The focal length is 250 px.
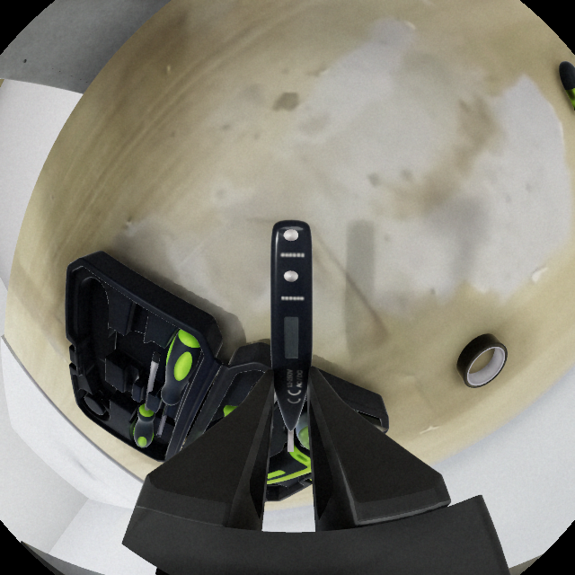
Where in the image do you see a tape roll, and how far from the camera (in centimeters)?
(483, 376), 18.3 centimeters

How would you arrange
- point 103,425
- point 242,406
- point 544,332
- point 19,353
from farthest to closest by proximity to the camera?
point 19,353 → point 103,425 → point 544,332 → point 242,406

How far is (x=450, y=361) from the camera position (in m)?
0.19

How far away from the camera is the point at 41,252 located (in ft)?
0.64

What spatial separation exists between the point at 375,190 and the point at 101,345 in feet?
0.95

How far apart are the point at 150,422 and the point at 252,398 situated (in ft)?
0.76

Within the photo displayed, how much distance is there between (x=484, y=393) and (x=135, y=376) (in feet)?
1.20

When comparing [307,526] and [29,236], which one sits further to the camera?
[307,526]

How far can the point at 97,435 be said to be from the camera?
32.7 cm

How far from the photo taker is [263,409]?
7.2 centimetres

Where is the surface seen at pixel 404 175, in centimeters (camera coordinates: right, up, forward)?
(7.7, 7.3, 14.3)

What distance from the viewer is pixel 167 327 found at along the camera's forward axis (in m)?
0.17

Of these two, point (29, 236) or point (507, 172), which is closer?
point (507, 172)

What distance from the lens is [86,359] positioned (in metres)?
0.21

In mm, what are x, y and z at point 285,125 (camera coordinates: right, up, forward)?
(-1, 103, 140)

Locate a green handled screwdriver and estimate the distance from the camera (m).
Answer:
(146,437), 0.233 m

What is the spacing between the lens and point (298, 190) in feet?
0.51

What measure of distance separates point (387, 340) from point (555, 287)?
0.20 meters

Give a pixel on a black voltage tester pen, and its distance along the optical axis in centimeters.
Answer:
[291,361], 10.2 centimeters

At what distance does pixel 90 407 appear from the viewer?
0.768 ft
